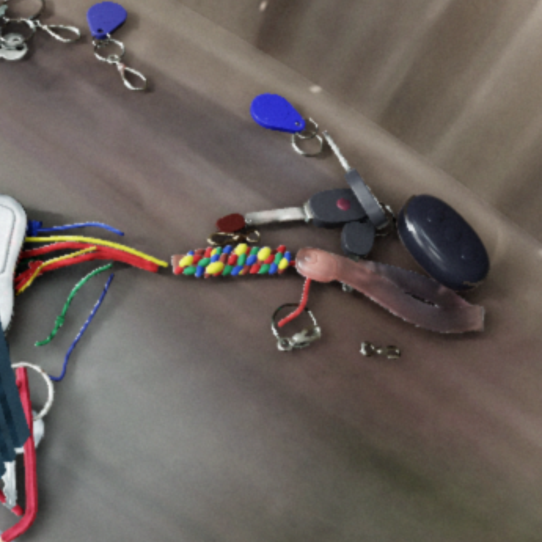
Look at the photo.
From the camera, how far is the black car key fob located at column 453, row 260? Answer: 33.2 cm.
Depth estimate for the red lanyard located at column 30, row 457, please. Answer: 23.5 cm.
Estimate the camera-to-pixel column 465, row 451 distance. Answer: 30.4 cm.
